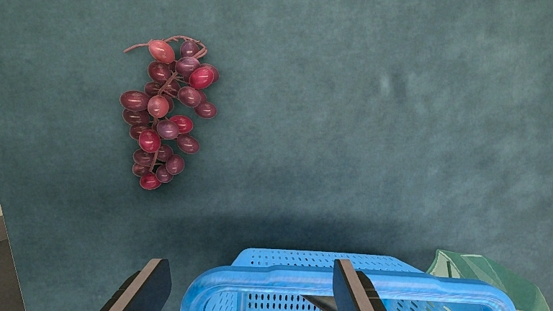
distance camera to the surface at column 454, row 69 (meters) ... 0.241
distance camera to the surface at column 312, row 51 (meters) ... 0.233
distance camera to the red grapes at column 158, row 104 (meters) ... 0.193
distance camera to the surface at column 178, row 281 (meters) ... 0.259
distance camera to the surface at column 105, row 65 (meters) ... 0.226
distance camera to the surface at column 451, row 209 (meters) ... 0.262
